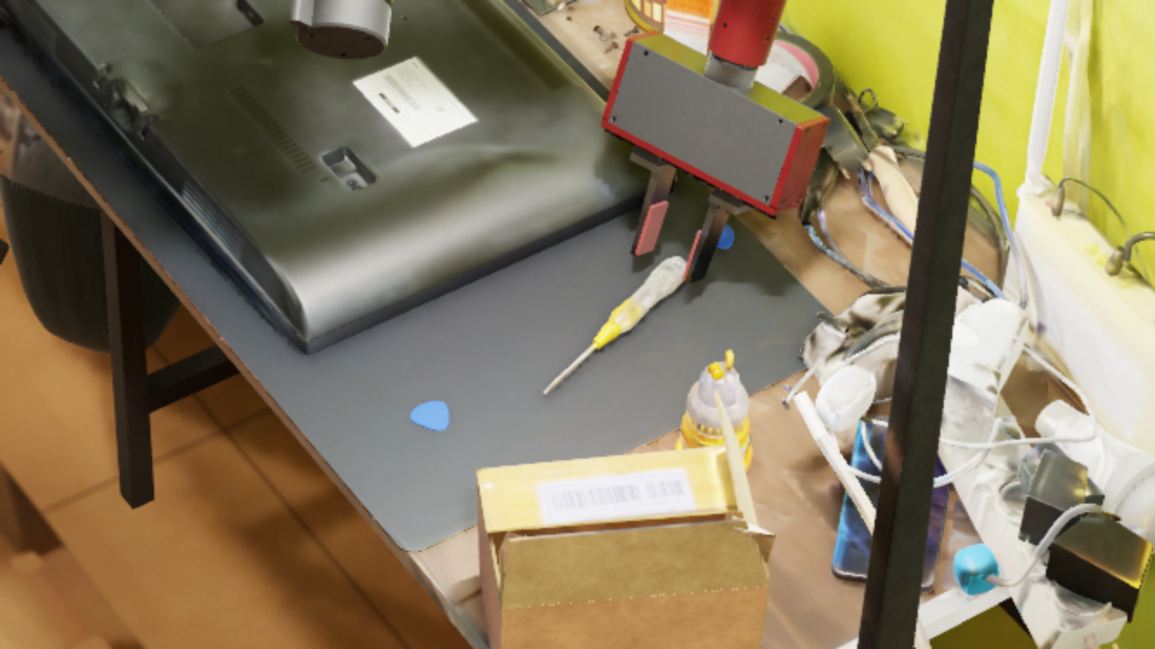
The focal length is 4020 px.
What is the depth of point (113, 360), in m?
3.710
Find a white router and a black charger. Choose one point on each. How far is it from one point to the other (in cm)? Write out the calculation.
White router: at (1119, 359), depth: about 292.4 cm
Black charger: at (1119, 577), depth: about 279.5 cm
Offset across the image: about 15.3 cm
Depth offset = 292.4 - 279.5 = 12.9 cm
Distance = sqrt(offset across the image^2 + depth offset^2) = sqrt(15.3^2 + 12.9^2) = 20.0 cm
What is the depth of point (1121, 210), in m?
3.003
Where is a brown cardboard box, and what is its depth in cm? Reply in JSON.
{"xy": [624, 616], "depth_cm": 271.6}
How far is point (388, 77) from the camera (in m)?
3.144
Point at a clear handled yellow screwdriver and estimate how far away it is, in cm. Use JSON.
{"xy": [667, 281], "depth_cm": 304.3}
